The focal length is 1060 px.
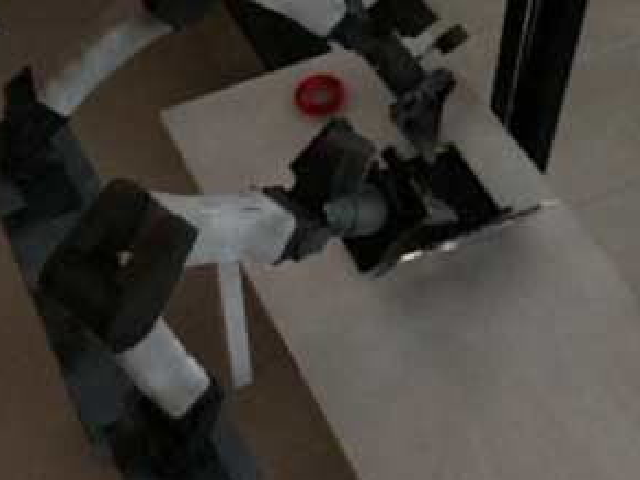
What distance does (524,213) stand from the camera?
1.307m

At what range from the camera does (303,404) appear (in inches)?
83.88

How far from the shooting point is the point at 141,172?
2504 millimetres

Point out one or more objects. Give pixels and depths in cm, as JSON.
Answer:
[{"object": "red ring", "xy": [305, 86], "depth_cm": 160.7}]

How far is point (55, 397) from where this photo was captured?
2144 millimetres

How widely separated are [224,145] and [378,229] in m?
0.414

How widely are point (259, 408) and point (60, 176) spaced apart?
0.812 meters

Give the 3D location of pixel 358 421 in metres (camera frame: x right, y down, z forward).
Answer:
(0.047, 0.221, 1.286)

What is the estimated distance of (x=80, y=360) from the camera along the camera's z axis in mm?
1770

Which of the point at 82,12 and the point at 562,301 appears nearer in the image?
the point at 562,301

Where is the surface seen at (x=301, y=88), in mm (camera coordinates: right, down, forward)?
(-28, -228, 1602)

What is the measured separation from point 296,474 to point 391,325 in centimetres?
76.5

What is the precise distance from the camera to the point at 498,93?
5.215 ft

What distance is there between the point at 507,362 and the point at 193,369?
0.443 meters

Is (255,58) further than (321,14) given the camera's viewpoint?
Yes

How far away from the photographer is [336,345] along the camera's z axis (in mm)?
1351

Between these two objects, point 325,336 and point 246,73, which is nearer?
point 325,336

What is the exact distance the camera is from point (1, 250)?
236.7cm
